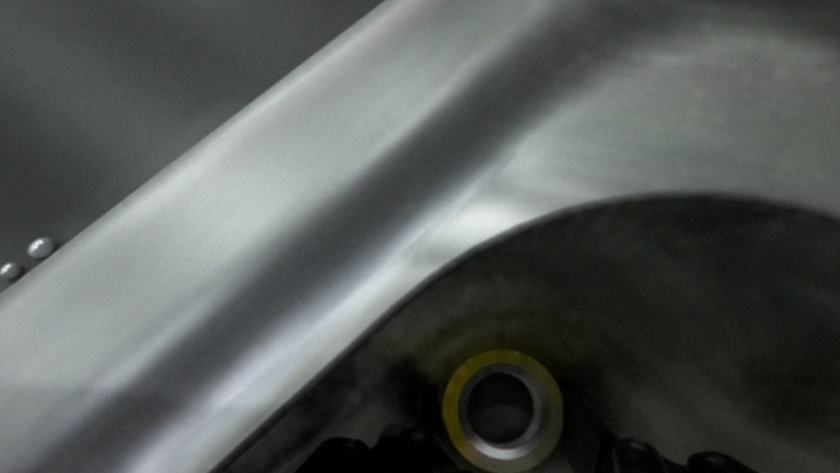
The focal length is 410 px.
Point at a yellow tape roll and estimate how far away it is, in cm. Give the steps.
Location: (528, 444)
Opposite edges: (443, 411), (563, 411)
Size in the image = 563 - 443 = 120 px
Real size ≈ 4.5 cm
Distance = focal length * real size / size in the image = 410 * 4.5 / 120 = 15.4 cm
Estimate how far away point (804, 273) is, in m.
0.058
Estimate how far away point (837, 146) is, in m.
0.047
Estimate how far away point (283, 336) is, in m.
0.043
